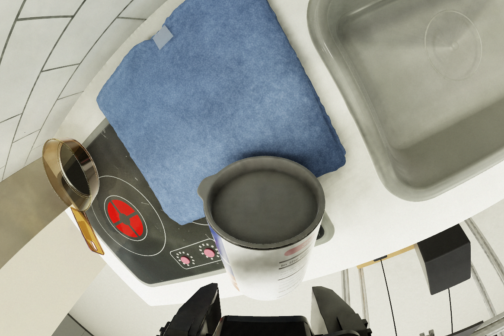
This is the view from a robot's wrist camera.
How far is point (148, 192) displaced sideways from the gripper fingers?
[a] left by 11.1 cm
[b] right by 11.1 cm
a

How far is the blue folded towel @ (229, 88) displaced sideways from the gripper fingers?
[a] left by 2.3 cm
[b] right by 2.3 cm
a

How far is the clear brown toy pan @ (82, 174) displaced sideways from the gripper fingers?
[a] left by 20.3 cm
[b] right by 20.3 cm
a

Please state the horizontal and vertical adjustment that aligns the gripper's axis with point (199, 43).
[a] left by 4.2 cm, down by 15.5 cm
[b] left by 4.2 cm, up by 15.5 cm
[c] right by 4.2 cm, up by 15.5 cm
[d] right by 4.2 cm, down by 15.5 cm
b

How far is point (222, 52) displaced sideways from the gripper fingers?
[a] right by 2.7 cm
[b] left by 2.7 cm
b

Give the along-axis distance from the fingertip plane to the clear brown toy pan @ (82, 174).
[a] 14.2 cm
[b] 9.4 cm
b

